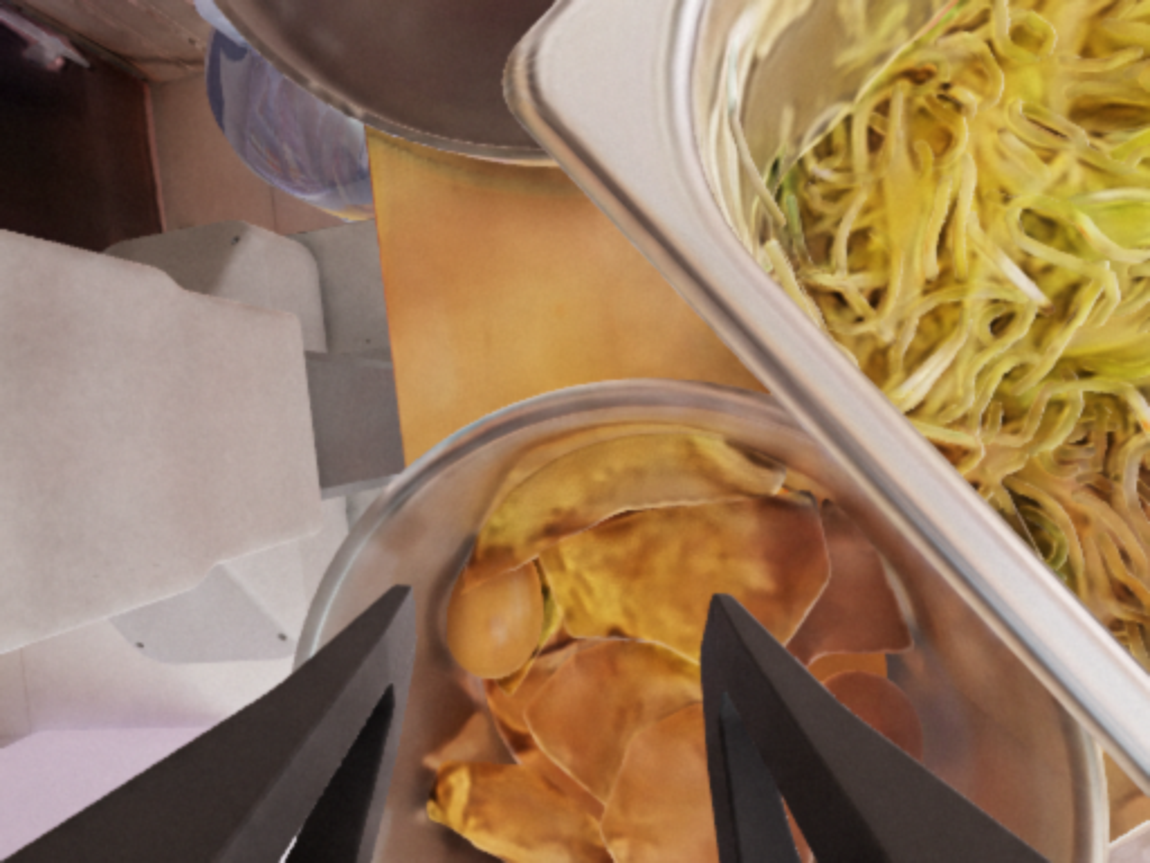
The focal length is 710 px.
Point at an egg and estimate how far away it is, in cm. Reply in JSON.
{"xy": [477, 619], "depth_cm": 25.2}
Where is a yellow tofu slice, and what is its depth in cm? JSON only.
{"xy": [598, 571], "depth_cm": 24.4}
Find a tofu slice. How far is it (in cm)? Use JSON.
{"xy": [735, 473], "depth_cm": 23.2}
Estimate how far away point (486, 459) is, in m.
0.20
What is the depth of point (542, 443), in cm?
20.9
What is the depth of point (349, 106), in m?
0.26
